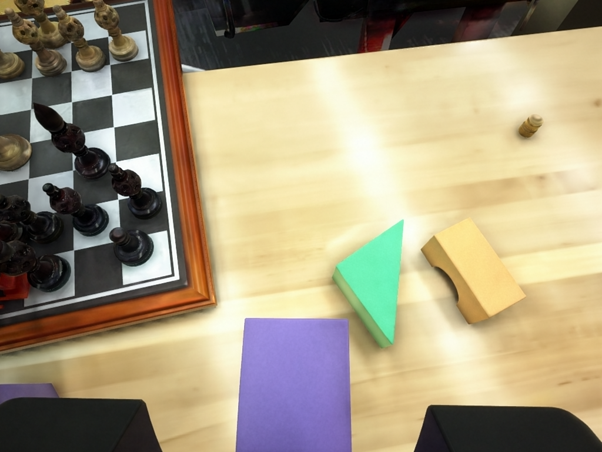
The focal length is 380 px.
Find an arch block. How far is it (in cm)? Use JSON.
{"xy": [446, 248], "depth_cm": 31.5}
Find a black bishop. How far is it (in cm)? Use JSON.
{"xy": [96, 168], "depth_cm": 34.7}
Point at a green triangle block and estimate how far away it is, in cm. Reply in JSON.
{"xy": [370, 286], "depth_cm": 30.4}
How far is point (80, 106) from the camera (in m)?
0.383
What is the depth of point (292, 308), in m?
0.333
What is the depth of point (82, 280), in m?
0.319
